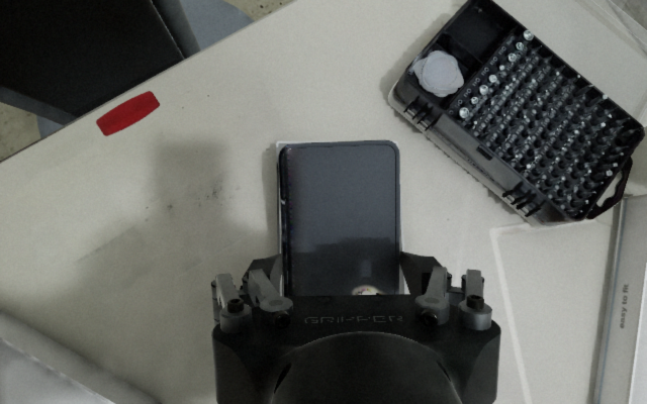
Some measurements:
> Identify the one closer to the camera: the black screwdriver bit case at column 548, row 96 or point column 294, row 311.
point column 294, row 311
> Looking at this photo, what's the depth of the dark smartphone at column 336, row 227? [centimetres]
22.2
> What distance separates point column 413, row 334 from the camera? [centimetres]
11.3
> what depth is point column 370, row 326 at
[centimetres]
11.8
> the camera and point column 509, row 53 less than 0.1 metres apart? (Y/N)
N
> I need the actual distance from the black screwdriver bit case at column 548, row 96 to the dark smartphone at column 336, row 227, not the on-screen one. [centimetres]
18.4
